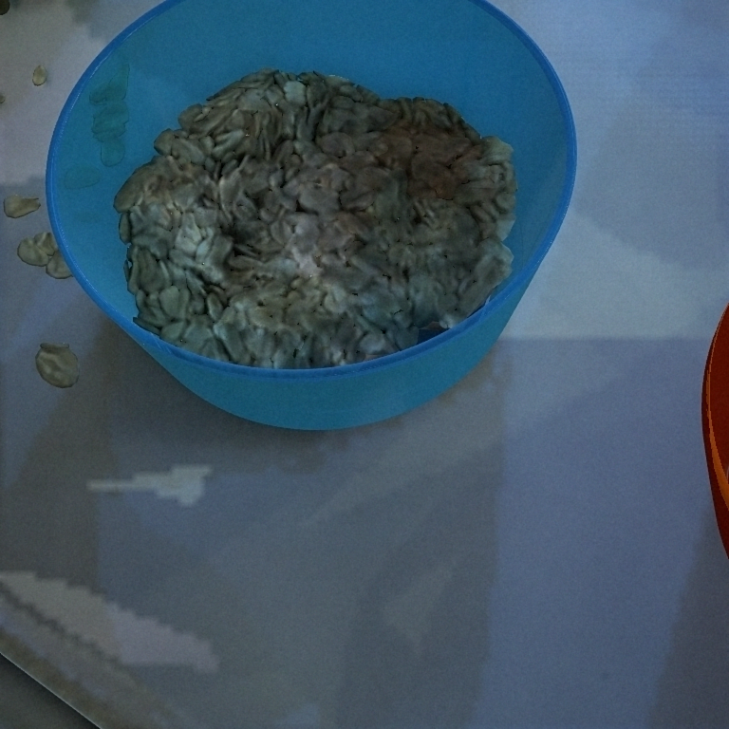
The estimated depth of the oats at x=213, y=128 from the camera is 35 cm.
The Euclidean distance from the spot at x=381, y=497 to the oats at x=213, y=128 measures 10 cm.
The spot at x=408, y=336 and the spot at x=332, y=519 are 5 cm apart.
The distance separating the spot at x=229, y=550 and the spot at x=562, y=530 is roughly 8 cm.
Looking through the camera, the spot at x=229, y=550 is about 32 cm away.
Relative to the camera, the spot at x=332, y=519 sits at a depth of 32 cm.
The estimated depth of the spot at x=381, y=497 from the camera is 32 cm.
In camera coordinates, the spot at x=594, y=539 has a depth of 31 cm.
